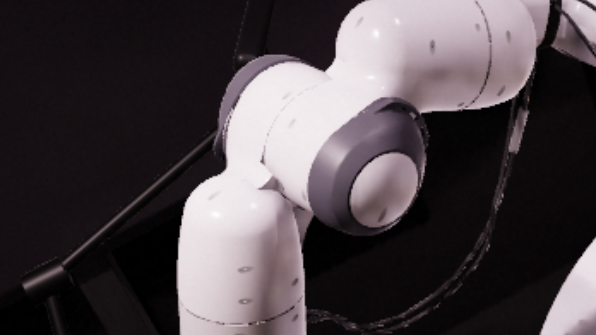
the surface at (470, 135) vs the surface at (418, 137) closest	The surface at (418, 137)
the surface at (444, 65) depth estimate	1.43 m
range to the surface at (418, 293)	3.24 m
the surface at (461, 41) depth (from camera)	1.43 m
